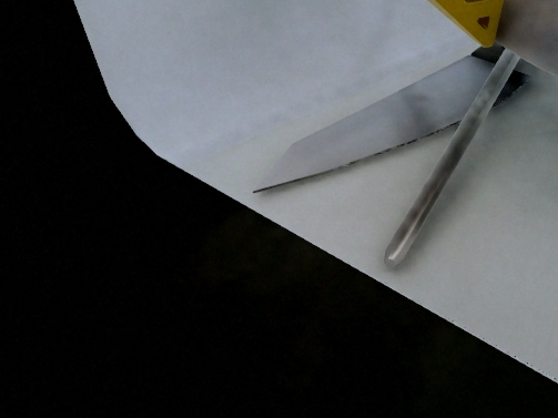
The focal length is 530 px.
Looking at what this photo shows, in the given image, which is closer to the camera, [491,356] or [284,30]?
[491,356]

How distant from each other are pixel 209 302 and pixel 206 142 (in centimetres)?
9.9

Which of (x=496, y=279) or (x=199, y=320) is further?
(x=199, y=320)

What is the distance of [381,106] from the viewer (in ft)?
0.912

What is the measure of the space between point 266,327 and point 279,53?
0.560ft

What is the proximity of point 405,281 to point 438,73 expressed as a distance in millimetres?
180

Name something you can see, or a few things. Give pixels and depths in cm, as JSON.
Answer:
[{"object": "black handled sharpening steel", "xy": [484, 106], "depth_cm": 23.6}]

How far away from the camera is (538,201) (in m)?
0.195

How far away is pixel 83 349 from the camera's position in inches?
7.52

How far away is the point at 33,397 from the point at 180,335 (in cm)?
5.0

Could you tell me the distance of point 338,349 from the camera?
0.566 feet

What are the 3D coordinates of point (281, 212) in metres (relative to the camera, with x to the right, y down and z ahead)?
(0.001, 0.001, 0.214)

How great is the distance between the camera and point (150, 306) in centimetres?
20.6

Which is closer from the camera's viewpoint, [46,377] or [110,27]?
[46,377]

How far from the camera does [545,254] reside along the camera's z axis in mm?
168

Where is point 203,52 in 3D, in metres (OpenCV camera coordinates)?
(-0.038, -0.079, 0.272)

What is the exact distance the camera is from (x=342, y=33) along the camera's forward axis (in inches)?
12.65

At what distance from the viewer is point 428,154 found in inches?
9.42
